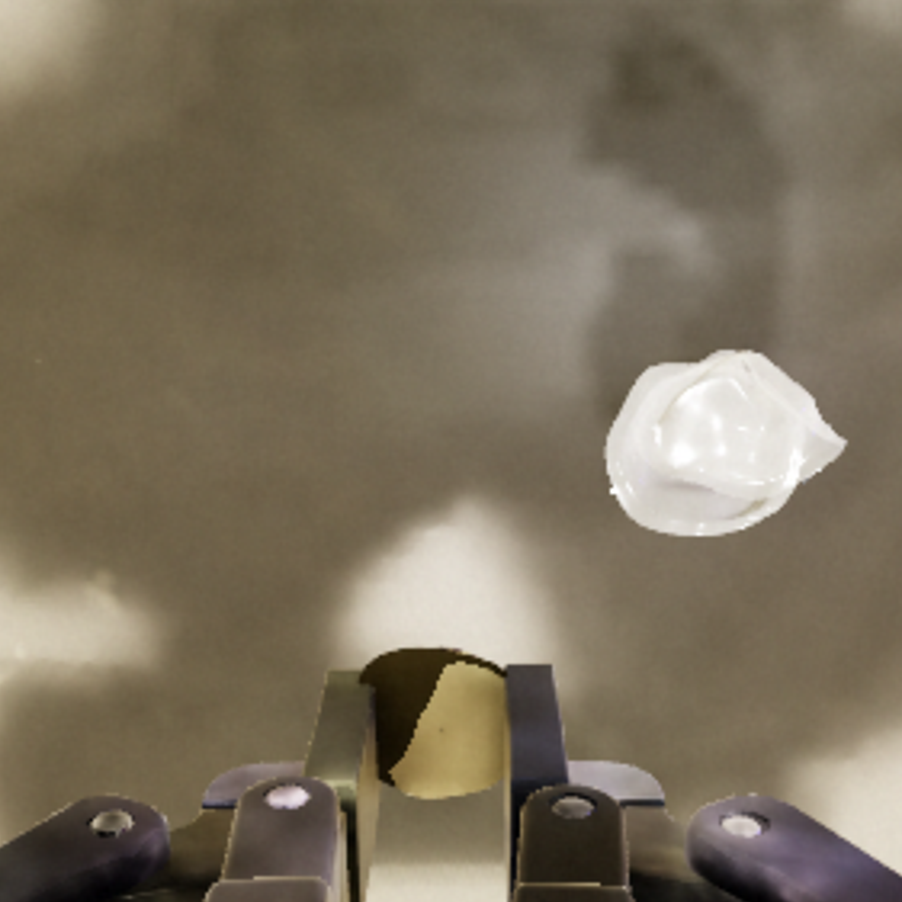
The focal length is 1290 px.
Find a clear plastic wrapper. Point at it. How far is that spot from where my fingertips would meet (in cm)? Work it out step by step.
Where the fingertips would meet: at (442, 727), depth: about 19.4 cm
Clear plastic wrapper: at (717, 476), depth: about 25.9 cm
Ahead = object depth - fingertip depth = 25.9 - 19.4 = 6.5 cm
Right of the fingertips: about 5.3 cm
Down from the fingertips: about -4.5 cm
Distance = sqrt(ahead^2 + right^2 + down^2) = sqrt(6.5^2 + 5.3^2 + (-4.5)^2) = 9.5 cm
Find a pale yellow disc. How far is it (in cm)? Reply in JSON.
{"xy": [457, 698], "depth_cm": 18.6}
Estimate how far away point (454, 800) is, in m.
0.33
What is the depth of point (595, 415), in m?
0.29
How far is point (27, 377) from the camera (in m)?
0.29
